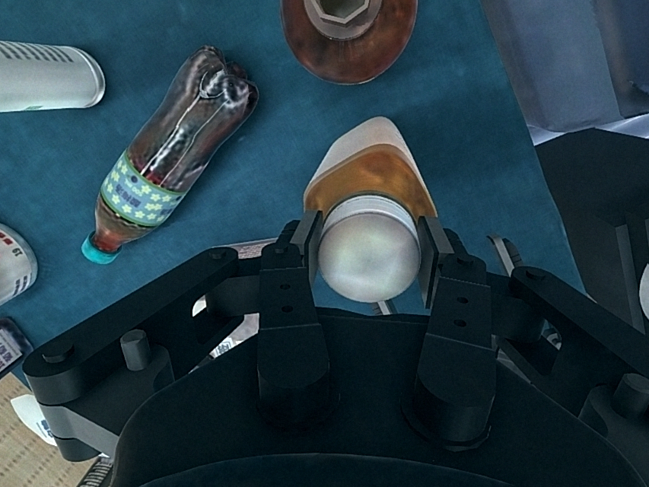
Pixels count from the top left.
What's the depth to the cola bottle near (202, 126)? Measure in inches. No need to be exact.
11
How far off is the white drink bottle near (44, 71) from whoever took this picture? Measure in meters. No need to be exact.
0.27
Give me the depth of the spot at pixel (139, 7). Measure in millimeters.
308
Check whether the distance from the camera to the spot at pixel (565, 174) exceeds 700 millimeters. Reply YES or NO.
NO.
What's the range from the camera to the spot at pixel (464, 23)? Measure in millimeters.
287
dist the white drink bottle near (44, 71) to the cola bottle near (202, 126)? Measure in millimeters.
120
